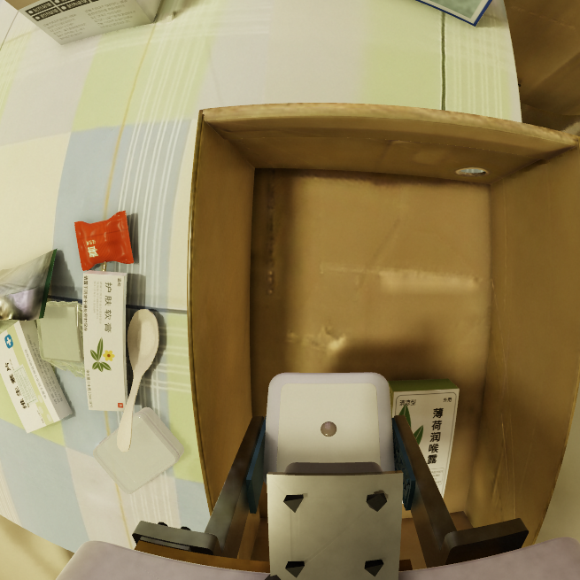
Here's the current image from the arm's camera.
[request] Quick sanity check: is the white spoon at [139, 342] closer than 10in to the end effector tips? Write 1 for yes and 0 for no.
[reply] 1
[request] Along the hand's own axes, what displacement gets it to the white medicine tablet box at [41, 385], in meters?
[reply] Left by 0.295m, down by 0.040m, forward by 0.089m
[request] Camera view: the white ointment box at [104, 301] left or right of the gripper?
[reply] Left
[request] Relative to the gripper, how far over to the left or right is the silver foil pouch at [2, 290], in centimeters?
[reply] Left by 31.2cm
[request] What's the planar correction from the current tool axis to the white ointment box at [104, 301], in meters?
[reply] Left by 0.188m, up by 0.051m
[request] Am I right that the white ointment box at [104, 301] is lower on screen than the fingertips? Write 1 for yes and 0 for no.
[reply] 0
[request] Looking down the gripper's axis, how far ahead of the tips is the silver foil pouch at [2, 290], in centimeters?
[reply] 7.2cm
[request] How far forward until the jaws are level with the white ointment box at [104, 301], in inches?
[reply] 3.6in
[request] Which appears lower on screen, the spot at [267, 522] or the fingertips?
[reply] The spot at [267, 522]
